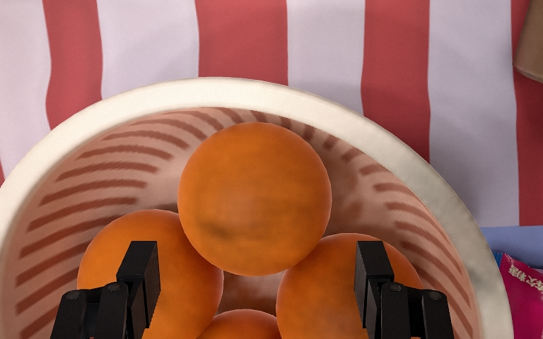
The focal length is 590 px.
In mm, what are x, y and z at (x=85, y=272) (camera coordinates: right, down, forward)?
(-74, 41, 234)

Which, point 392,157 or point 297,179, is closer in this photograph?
point 392,157

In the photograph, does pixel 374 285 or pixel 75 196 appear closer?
pixel 374 285

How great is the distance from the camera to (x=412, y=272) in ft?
0.759

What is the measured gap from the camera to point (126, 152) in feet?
0.795

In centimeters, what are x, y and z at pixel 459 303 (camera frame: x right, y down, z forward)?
(6.8, 4.9, 21.4)

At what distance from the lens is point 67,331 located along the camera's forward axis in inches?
5.51

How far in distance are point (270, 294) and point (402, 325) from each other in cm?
14.9

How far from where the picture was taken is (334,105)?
0.575ft

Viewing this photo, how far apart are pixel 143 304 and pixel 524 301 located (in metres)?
0.167

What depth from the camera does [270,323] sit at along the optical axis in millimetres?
253

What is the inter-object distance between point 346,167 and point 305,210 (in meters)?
0.051

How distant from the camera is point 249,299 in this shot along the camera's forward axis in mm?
288

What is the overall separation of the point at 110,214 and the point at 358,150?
0.116 m

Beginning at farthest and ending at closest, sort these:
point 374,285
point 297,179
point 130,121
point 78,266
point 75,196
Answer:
point 78,266, point 75,196, point 297,179, point 130,121, point 374,285

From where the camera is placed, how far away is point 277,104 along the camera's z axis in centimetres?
17.7

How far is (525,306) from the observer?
0.249 metres
